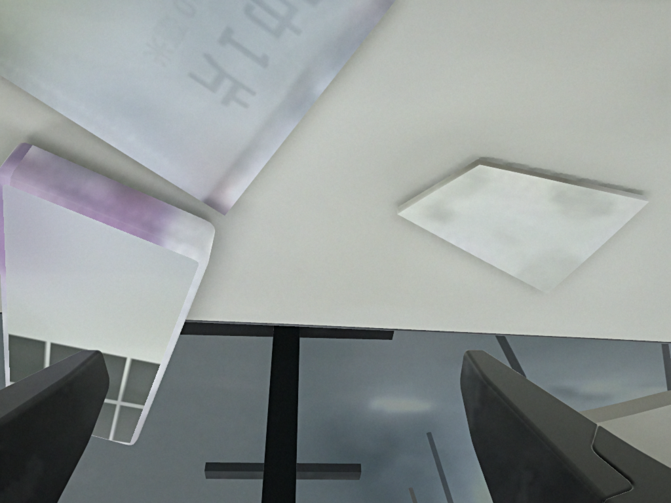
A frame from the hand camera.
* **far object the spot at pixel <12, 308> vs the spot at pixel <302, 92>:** spot at pixel <12, 308>
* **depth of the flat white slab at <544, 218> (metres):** 0.190
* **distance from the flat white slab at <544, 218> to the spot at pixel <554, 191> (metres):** 0.011
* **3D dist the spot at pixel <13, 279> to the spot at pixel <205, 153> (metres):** 0.080
